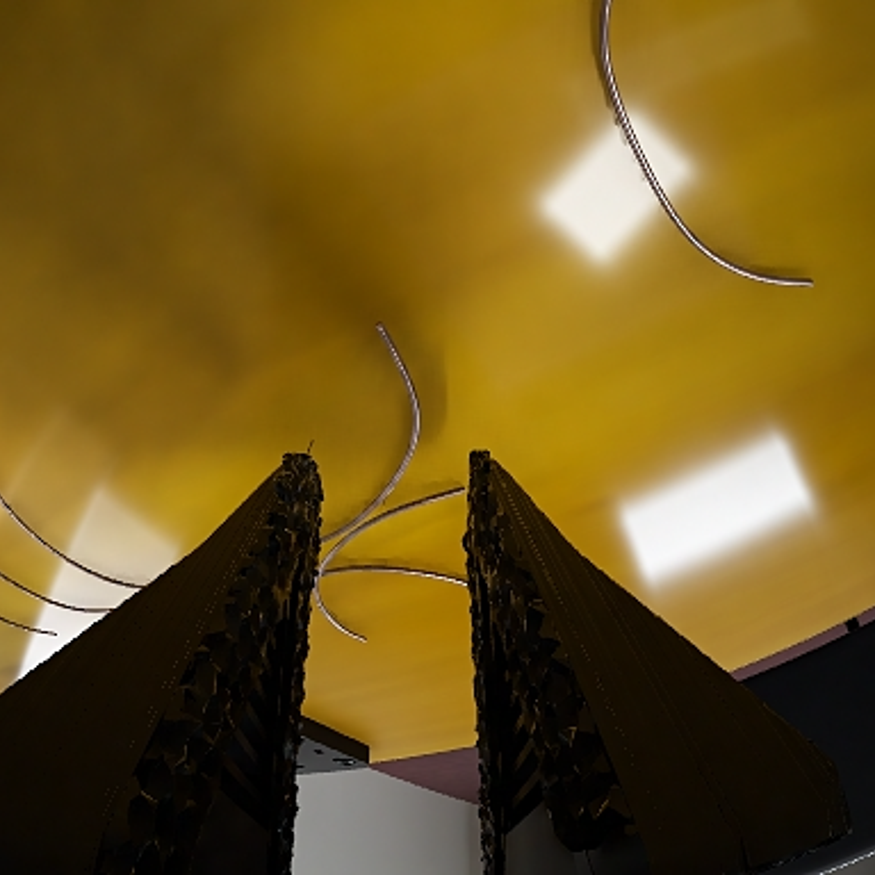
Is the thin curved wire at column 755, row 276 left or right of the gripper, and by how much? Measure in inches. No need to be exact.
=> Close to 3 inches right.
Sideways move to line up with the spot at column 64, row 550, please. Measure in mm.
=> About 104 millimetres left, I think.
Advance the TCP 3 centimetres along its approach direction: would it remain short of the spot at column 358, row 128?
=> nope
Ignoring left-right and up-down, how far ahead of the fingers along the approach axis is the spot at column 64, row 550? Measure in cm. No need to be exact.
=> 2 centimetres along the approach axis.
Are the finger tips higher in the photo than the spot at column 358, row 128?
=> Nope.
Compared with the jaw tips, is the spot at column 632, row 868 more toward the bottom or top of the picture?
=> The spot at column 632, row 868 is closer to the bottom edge than the jaw tips.
